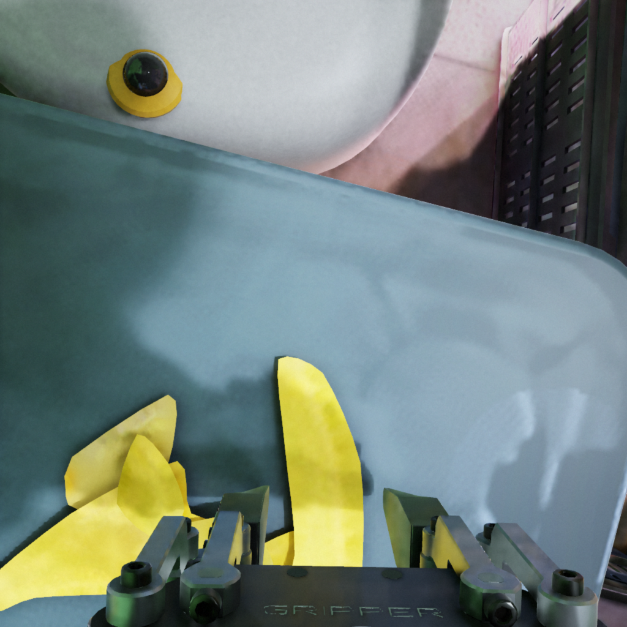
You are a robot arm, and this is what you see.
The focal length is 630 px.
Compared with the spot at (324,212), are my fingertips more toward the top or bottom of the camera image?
The fingertips are closer to the bottom edge than the spot at (324,212).
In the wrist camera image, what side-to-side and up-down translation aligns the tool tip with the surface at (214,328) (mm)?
Approximately 41 mm left and 60 mm up.
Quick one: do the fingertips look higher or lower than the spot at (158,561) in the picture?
The fingertips are higher in the picture.
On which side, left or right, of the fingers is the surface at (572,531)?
The surface at (572,531)? right.
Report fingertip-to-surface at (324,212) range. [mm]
I estimate 104 mm.
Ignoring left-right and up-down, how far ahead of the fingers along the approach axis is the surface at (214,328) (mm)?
6 mm or so.
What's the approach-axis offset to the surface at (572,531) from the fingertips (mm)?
About 11 mm.
